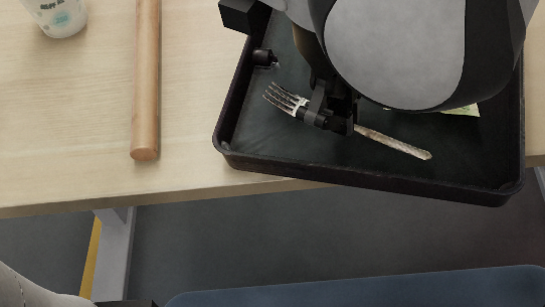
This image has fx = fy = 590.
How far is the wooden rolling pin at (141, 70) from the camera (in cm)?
61.4
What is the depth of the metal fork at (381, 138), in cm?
54.7
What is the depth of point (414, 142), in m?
0.57
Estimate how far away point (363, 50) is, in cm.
25.4
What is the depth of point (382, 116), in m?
0.59
